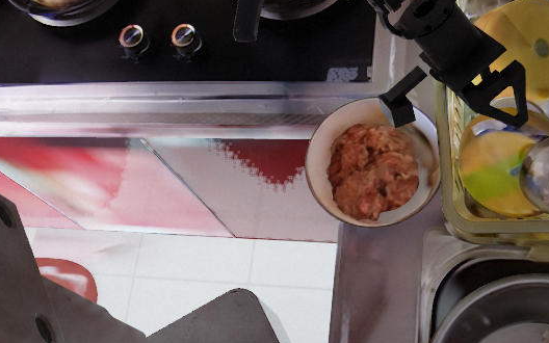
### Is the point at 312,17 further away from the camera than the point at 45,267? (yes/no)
No.

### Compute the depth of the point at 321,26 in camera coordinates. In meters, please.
1.313

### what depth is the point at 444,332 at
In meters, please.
1.115

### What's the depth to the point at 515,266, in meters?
1.172

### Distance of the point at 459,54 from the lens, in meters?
0.839

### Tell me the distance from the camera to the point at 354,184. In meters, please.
1.168

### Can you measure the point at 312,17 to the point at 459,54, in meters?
0.518

